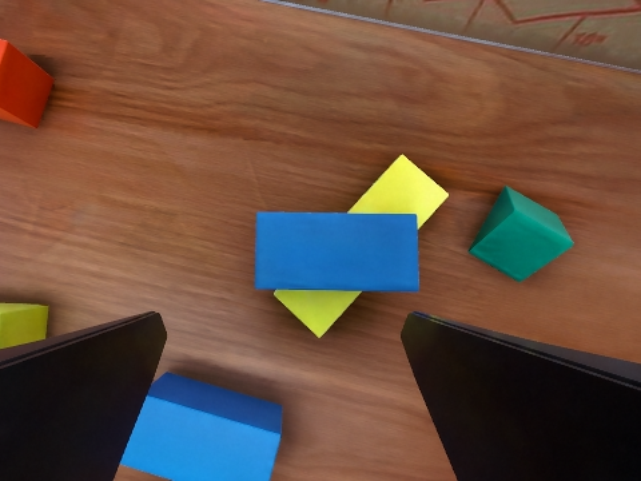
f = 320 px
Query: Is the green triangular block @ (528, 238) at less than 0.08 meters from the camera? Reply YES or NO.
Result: NO
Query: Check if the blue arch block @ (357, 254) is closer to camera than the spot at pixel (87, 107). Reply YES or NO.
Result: YES
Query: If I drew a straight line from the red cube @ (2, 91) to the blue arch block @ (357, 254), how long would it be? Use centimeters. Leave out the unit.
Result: 17.6
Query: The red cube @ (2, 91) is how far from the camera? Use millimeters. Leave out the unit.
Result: 127
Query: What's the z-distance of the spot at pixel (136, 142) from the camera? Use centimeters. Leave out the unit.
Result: 15.6
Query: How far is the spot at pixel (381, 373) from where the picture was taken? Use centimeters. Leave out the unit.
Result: 16.0
